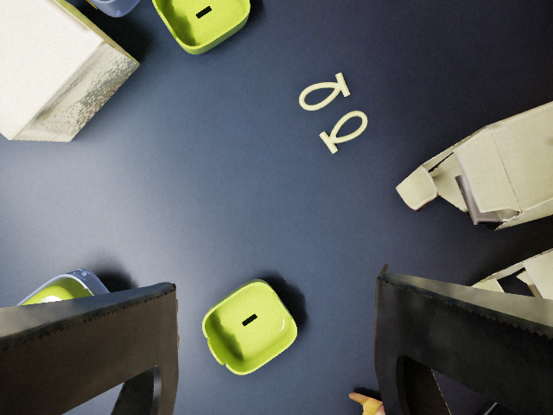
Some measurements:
Operator: How far back from the lens is point (156, 259)? A rough figure will do.
Robot: Approximately 32cm
Operator: How far away from the viewer does the green open container at (253, 335) sit? A rough figure will do.
Robot: Approximately 32cm
Operator: distance camera point (374, 77)
A rough figure will do.
Robot: Approximately 32cm
Operator: Compare the depth of point (316, 278) and the empty cream box at (509, 179). Which is farther?
Robot: Point (316, 278)
Operator: Is point (234, 224) less than 69cm out from the lens?
Robot: Yes
Operator: What is the direct line distance between point (511, 130) and the green open container at (253, 335)? A rough figure will do.
Robot: Approximately 18cm
Operator: What's the distance from my viewpoint to point (511, 130)? A rough figure will do.
Robot: Approximately 28cm
Operator: Estimate the real-world distance between the empty cream box at (509, 179) and point (234, 224). A rough figure will do.
Robot: Approximately 15cm
